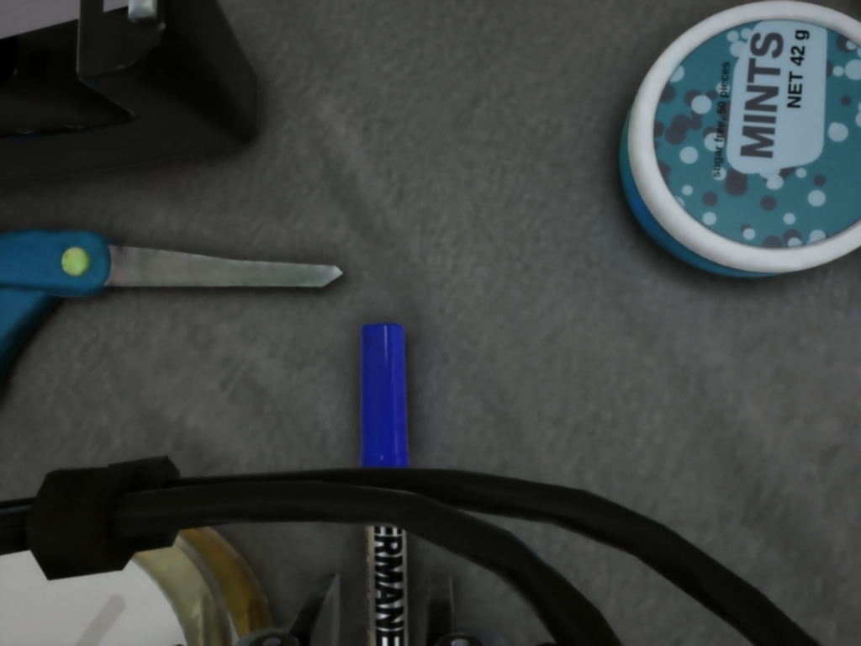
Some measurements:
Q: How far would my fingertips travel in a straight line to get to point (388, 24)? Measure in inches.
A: Around 7.7 in, I'd say.
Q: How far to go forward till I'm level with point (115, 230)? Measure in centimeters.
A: I'd say 2.2 cm.
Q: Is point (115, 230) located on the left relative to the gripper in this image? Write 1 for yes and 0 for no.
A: 1
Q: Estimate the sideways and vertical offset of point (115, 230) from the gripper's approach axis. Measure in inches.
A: Shift 4.0 in left and 4.9 in up.
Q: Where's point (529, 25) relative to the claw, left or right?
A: Right, as far as I can tell.
